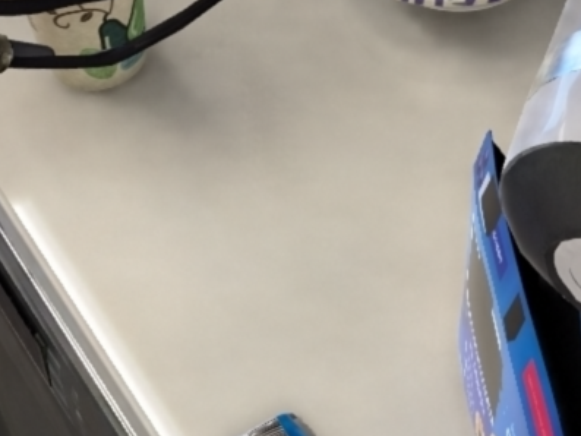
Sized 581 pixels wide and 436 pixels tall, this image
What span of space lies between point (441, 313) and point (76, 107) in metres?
0.265

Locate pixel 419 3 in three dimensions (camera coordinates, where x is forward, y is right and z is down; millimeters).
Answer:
(1372, 73, -121)

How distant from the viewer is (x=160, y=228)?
1330 millimetres

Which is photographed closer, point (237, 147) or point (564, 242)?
point (564, 242)

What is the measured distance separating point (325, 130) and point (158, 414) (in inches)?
8.19

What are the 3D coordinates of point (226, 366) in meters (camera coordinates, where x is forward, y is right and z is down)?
(1.262, -0.033, 0.077)

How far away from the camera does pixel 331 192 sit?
133.2 cm

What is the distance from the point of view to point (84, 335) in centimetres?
129.4

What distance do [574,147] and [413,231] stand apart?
0.558 meters

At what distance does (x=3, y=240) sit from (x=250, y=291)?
0.615ft

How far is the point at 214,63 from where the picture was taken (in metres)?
1.408

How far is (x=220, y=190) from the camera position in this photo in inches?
52.87

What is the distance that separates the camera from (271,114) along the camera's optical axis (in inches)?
54.16

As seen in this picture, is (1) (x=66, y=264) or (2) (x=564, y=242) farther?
(1) (x=66, y=264)

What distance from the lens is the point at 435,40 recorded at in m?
1.398

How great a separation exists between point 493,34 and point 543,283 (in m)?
0.259

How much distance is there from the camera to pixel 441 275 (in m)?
1.284

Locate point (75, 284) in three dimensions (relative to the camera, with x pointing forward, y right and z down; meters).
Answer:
(1.312, -0.115, 0.036)

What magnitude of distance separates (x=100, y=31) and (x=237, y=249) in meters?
0.152

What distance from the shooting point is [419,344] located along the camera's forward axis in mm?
1256
